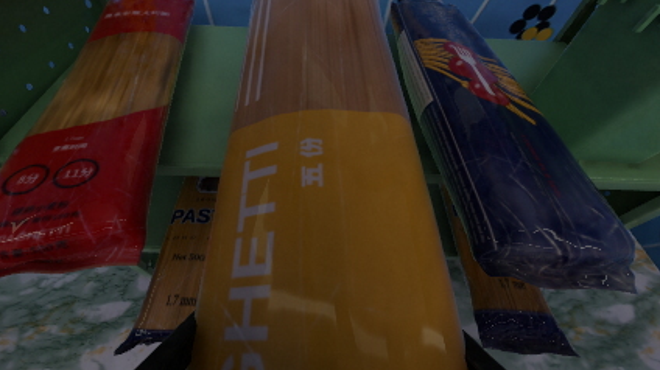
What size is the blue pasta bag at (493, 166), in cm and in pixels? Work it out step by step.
Physical size ≈ 23.2 cm
Edge pixels: (392, 27), (583, 289)
Size in the image = sqrt((583 - 392)^2 + (289 - 27)^2) = 324 px
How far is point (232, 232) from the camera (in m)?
0.092
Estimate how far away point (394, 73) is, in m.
0.126
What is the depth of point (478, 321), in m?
0.248
